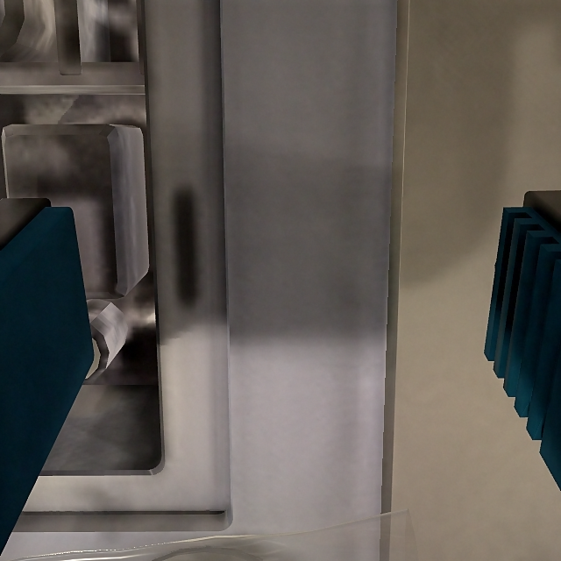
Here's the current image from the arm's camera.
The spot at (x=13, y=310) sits 6 cm from the camera.
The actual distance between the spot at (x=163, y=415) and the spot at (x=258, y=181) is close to 3 cm.
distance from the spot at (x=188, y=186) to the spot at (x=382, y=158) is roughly 2 cm
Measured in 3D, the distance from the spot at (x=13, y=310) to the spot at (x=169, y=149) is 3 cm.
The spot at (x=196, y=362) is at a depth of 8 cm.
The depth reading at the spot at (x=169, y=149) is 8 cm.
